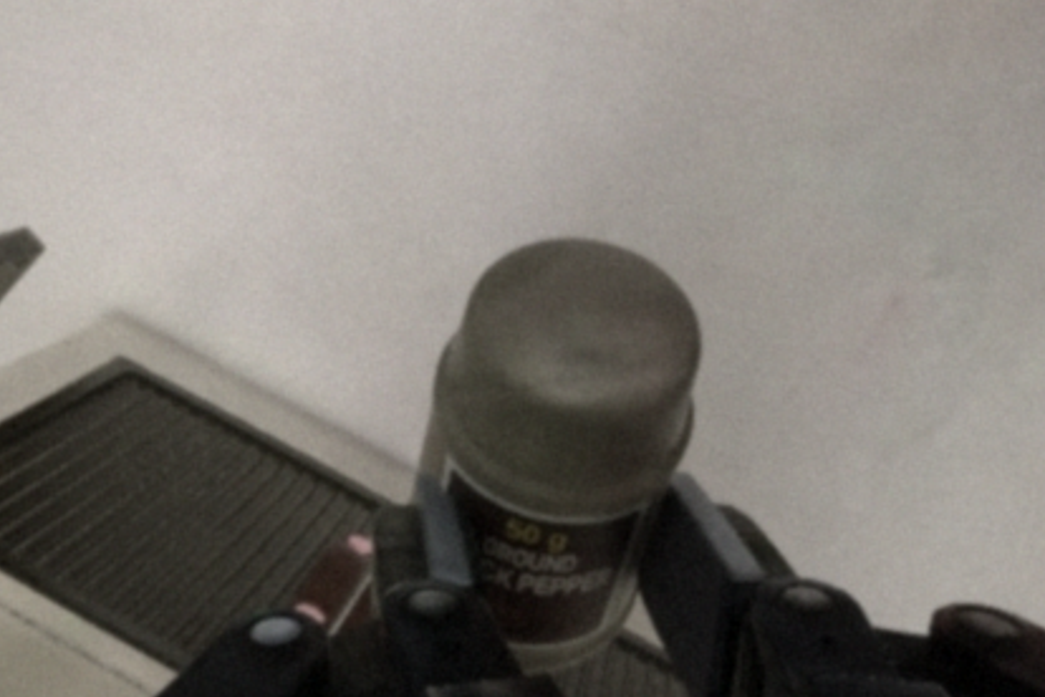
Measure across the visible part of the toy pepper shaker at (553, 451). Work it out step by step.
Physical size ≈ 3.5 cm
Edge pixels: (431, 410), (665, 490)
Apparent size = √((665 - 431)² + (490 - 410)²) = 247 px
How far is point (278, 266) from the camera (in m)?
0.630
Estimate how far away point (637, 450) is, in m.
0.136
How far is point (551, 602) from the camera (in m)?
0.160
